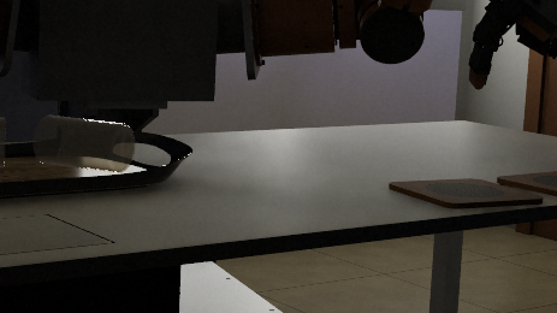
Operator: Between the spot at <479, 76> and the spot at <396, 195>, which is further from where the shot was taken?
[1] the spot at <479, 76>
[2] the spot at <396, 195>
Robot: 1
Operator: Does the spot at <159, 204> sit beyond the 0.9 meters mark from the camera?
[1] Yes
[2] No
Robot: 1
Operator: The clear glass at pixel <69, 145> to the wooden coaster at pixel <426, 192>, how far?
[1] 1.3 meters
[2] 0.3 meters
[3] 0.5 meters
[4] 0.8 meters
Robot: 3
Operator: Checking: how far is the spot at <442, 200> from my camera right now?
[1] 0.7 meters
[2] 1.5 meters
[3] 2.2 meters
[4] 1.0 meters
Robot: 2
Operator: If you measured from the camera, would the clear glass at pixel <69, 145> or the spot at <39, 25> be closer?
[1] the spot at <39, 25>
[2] the clear glass at pixel <69, 145>
Robot: 2
Operator: Farther one, the spot at <303, 170> or the spot at <71, 63>?
[1] the spot at <71, 63>
[2] the spot at <303, 170>
Robot: 1
